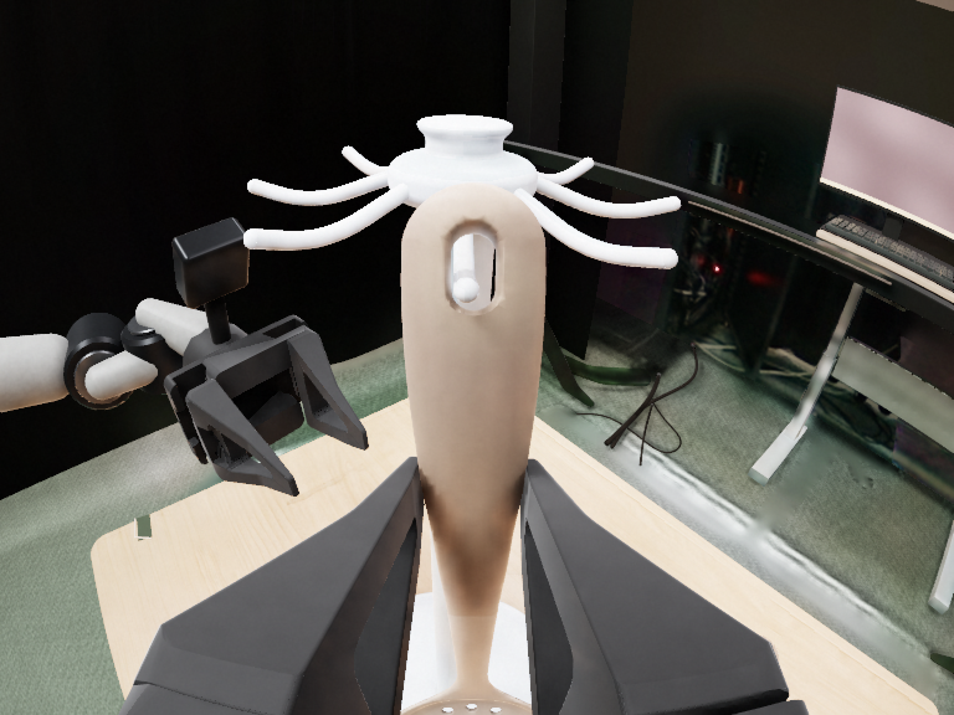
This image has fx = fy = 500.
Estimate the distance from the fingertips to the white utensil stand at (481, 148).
78 millimeters
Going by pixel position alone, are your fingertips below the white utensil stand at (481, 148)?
yes
